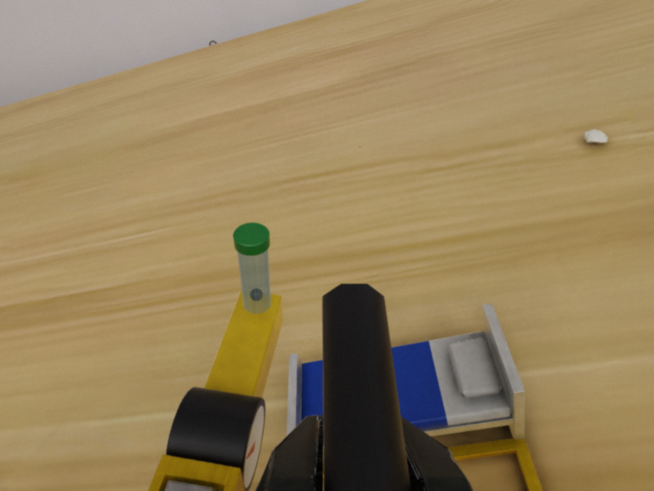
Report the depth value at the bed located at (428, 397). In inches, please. Around 9.6 inches.
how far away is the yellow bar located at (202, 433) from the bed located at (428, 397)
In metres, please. Around 0.157 metres.
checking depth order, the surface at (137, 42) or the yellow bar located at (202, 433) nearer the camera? The yellow bar located at (202, 433).
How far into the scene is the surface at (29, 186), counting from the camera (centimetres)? Around 65.6 centimetres.
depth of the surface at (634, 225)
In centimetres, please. Around 33.1 centimetres.
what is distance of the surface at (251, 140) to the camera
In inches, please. Around 22.7 inches.
